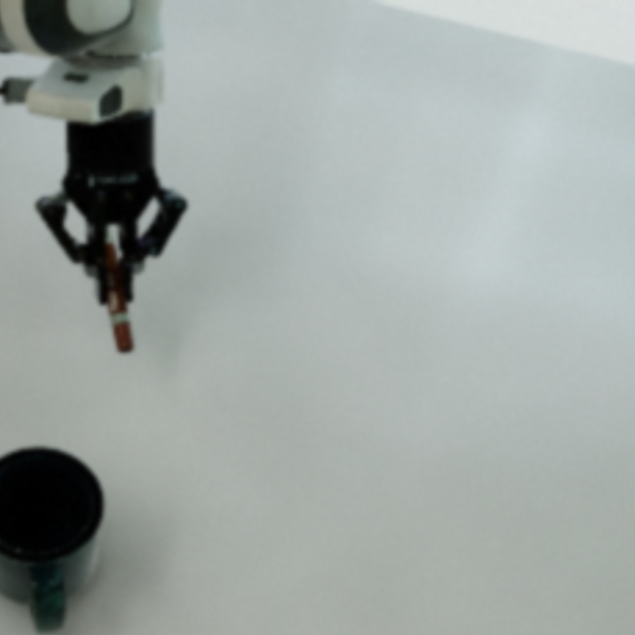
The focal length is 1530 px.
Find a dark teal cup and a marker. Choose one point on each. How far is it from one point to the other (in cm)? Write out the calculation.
Dark teal cup: pixel (51, 500), depth ~ 131.1 cm
Marker: pixel (115, 289), depth ~ 136.7 cm
Gap in the image plane ~ 19.1 cm
Depth gap = 136.7 - 131.1 = 5.6 cm
Total distance = sqrt(gap in the image plane**2 + depth gap**2) = sqrt(19.1**2 + 5.6**2) = 19.9 cm
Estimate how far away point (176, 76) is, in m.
1.63
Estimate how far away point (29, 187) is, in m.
1.52
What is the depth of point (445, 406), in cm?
145.1
